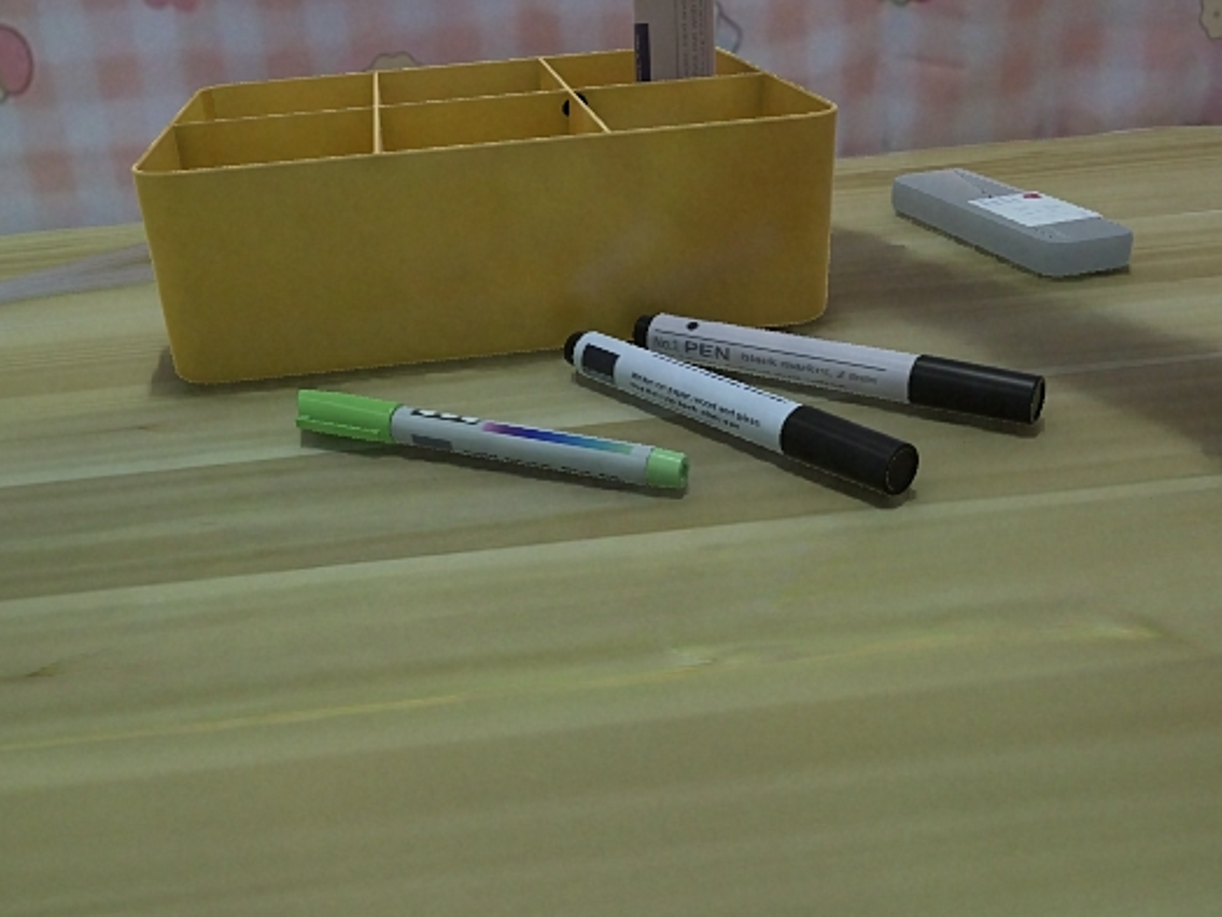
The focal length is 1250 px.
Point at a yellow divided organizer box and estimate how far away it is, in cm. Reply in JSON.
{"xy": [649, 171], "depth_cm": 45.5}
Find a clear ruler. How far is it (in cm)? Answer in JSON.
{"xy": [101, 278], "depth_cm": 61.1}
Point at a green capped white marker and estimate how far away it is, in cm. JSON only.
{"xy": [600, 458], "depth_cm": 37.2}
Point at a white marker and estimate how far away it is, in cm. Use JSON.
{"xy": [836, 365], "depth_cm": 41.8}
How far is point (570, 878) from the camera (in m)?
0.231
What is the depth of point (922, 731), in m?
0.262
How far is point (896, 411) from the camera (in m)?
0.410
